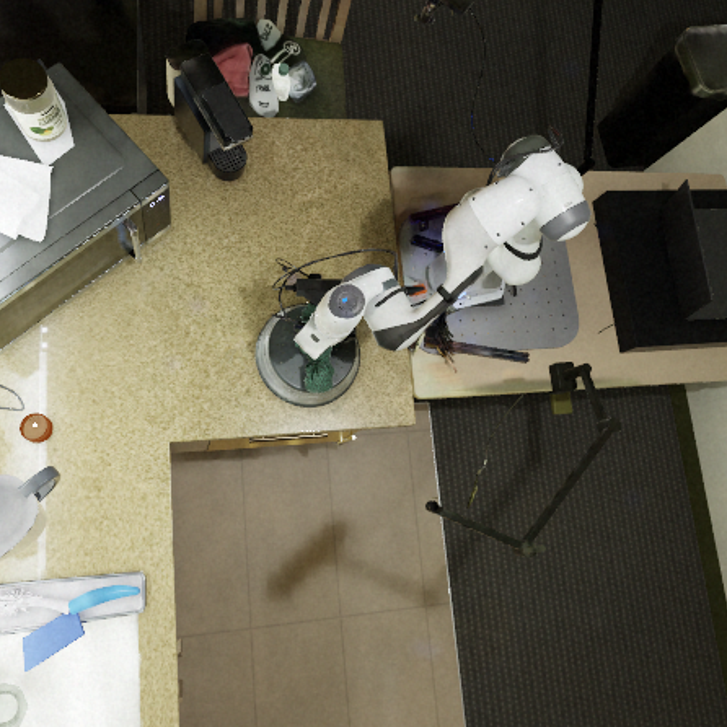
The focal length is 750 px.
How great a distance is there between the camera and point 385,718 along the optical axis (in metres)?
2.578

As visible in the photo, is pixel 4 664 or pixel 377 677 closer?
pixel 4 664

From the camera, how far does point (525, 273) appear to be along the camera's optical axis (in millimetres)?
1737

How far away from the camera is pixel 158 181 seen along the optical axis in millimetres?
1559

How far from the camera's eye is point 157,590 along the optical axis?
1688mm

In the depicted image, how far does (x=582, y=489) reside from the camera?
2.896m

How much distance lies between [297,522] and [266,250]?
1.118m

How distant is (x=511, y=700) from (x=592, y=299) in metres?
1.443

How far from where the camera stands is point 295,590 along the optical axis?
101.90 inches

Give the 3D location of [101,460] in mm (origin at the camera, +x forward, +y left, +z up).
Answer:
(1711, 598, -219)

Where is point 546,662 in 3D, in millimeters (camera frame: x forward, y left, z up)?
(2739, -649, -1058)

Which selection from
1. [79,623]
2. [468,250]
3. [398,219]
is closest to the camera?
[468,250]

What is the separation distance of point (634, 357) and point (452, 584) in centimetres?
105.5

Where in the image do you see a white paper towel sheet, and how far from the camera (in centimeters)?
(13, 188), 144.9 centimeters

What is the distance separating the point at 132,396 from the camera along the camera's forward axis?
175.2cm

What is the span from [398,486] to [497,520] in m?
0.395

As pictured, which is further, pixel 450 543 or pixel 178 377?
pixel 450 543

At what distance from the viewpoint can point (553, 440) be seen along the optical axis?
2907 millimetres
